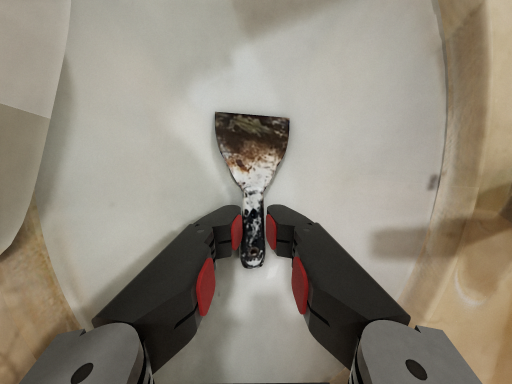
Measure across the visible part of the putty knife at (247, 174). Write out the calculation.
Real span ≈ 18.7 cm
Endpoints: (240, 260), (252, 115)
Span in the image = sqrt((252 - 240)^2 + (260 - 115)^2) = 145 px
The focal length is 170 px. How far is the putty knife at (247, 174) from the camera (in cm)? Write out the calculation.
Depth = focal length * real span / span in the image = 170 * 18.7 / 145 = 21.9 cm
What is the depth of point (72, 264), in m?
0.117
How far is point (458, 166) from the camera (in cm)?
13.3
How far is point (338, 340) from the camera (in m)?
0.093
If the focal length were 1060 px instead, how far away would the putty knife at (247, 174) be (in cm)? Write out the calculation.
Depth = focal length * real span / span in the image = 1060 * 18.7 / 145 = 136.7 cm
